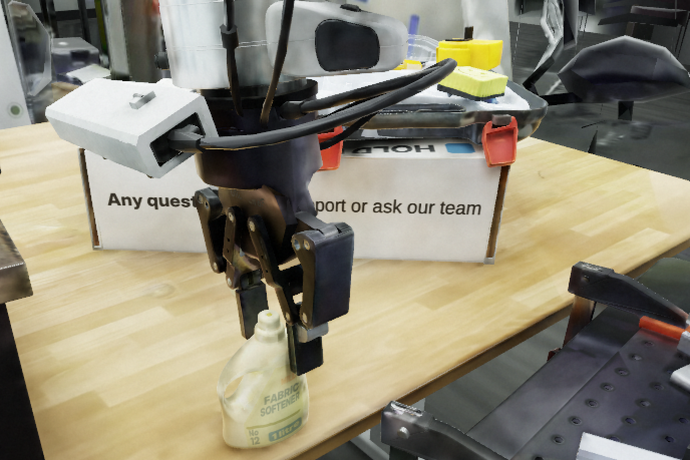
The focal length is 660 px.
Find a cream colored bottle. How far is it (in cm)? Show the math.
Position in the image: (279, 410)
Opposite edges: (217, 397), (306, 382)
Size in the image = sqrt((306 - 217)^2 + (397 - 382)^2) = 90 px
Physical size: about 6.1 cm
Distance = focal length * physical size / size in the image = 660 * 6.1 / 90 = 44.7 cm
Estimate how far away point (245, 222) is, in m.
0.404
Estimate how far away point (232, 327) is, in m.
0.575
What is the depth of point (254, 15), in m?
0.315
